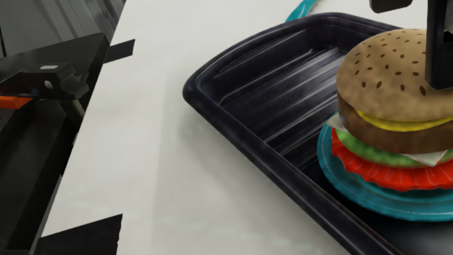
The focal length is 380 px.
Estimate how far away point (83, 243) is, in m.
0.210
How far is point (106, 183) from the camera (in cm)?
24.9
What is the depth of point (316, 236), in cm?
18.1
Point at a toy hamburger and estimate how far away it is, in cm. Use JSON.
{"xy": [401, 151], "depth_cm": 16.2}
